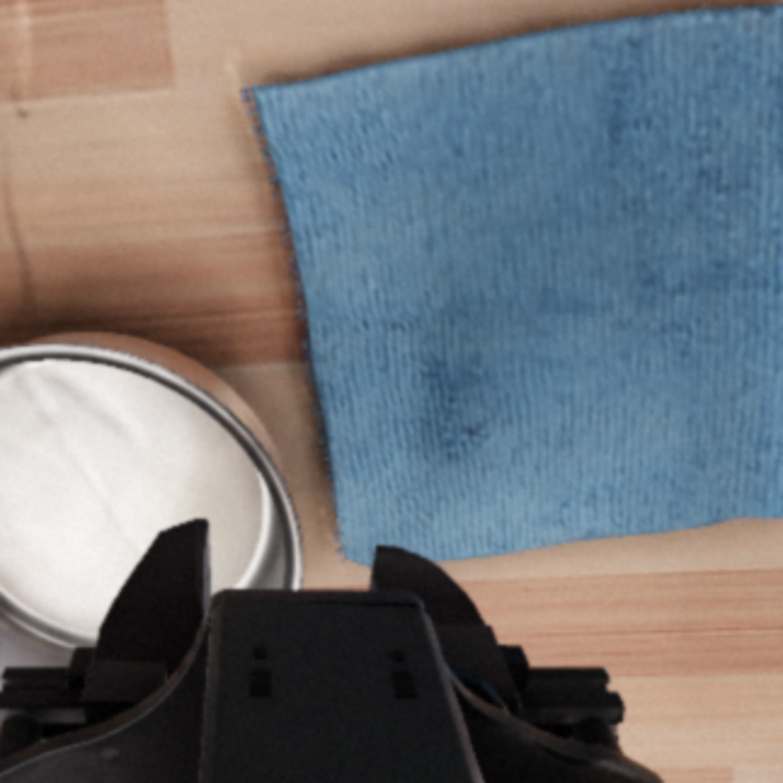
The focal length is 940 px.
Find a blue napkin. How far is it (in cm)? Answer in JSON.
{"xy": [641, 248], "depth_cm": 19.4}
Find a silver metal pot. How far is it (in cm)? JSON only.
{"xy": [52, 427], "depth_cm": 22.5}
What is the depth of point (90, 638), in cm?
24.8
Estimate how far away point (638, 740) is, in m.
0.25
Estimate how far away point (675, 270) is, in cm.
19.5
